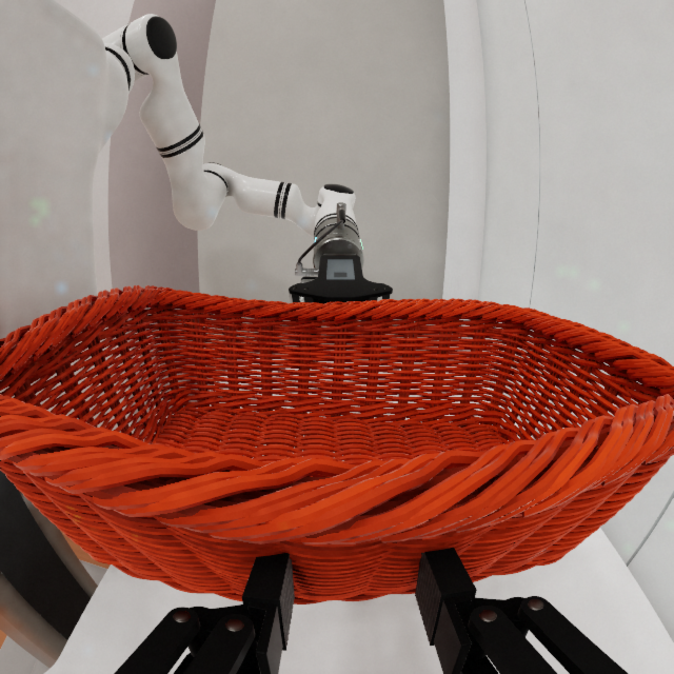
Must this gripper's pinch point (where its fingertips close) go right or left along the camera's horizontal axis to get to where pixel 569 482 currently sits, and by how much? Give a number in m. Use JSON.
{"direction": "right", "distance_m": 0.042}

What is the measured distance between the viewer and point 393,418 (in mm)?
233

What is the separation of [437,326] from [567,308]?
32.7 cm

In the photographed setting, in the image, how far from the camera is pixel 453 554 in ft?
0.223

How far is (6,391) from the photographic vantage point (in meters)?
0.089

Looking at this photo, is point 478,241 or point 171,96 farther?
point 478,241

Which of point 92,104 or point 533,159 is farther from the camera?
point 533,159

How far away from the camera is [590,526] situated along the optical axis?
3.50 inches

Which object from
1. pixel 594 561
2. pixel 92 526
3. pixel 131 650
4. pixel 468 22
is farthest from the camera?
pixel 468 22

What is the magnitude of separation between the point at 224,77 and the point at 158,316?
0.831m

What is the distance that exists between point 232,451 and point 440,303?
0.165 meters

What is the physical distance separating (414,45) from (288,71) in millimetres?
335

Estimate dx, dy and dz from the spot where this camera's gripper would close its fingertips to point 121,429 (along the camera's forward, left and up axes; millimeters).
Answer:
(81, 118, 13)

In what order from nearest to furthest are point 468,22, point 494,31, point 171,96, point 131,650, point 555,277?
point 131,650
point 171,96
point 555,277
point 494,31
point 468,22

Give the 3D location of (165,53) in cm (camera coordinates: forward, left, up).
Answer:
(27.6, 20.3, 33.6)

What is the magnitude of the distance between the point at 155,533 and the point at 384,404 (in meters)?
0.185

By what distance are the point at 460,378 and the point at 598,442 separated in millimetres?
173

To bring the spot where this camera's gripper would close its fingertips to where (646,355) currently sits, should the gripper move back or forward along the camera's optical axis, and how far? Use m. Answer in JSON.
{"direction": "forward", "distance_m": 0.039}

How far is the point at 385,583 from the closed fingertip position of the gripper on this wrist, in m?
0.028

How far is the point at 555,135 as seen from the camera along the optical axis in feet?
1.322

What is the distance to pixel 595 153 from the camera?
1.050 ft

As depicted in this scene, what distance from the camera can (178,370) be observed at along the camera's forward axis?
8.83 inches

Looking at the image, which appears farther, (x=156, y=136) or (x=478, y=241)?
(x=478, y=241)

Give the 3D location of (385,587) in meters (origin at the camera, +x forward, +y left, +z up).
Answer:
(0.093, -0.016, -0.083)

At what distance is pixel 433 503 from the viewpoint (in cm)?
5.2

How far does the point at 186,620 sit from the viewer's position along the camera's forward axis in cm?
4.4

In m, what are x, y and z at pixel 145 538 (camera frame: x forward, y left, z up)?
(0.069, 0.049, -0.052)
